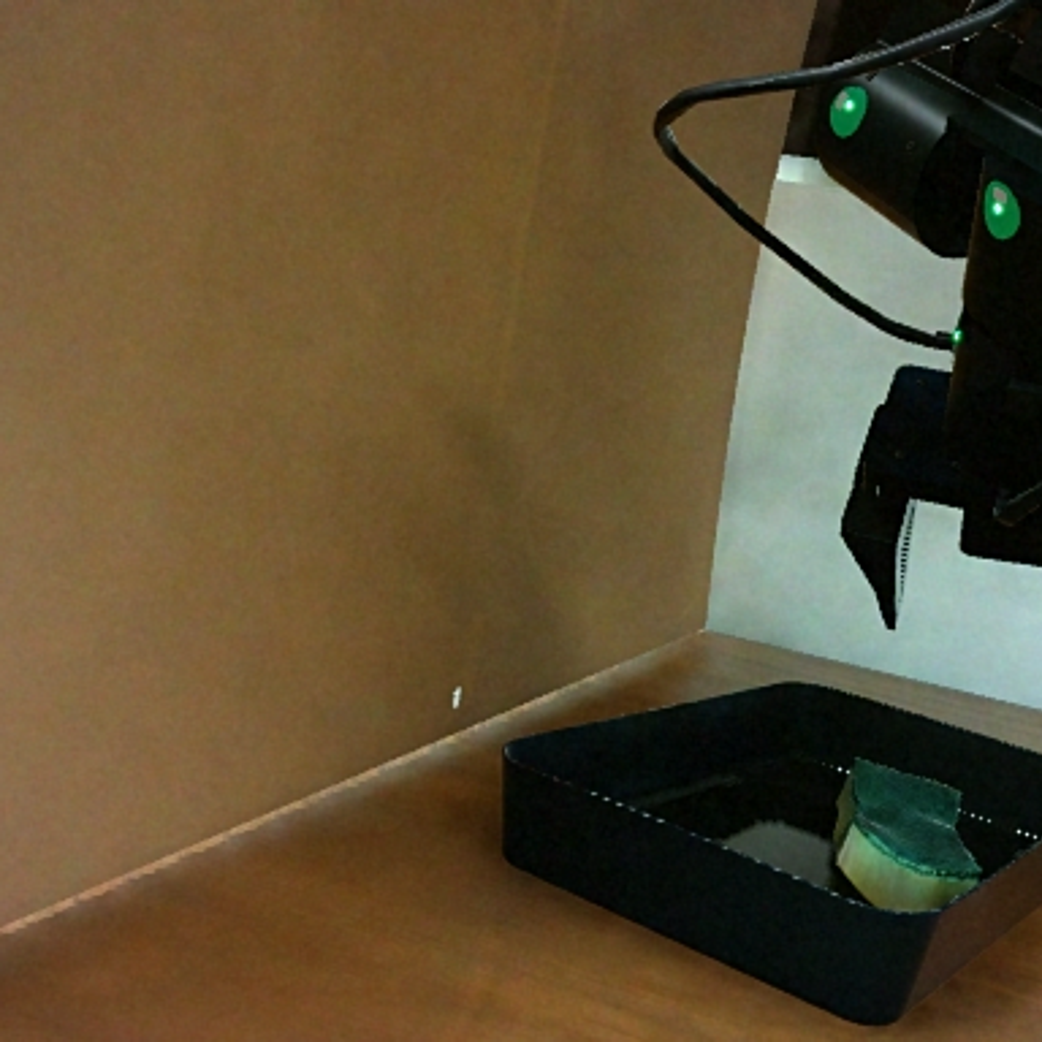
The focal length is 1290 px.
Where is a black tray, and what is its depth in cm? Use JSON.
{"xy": [723, 828], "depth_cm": 57.7}
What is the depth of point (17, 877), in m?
0.39
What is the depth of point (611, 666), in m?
0.85
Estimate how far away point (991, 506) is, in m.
0.43
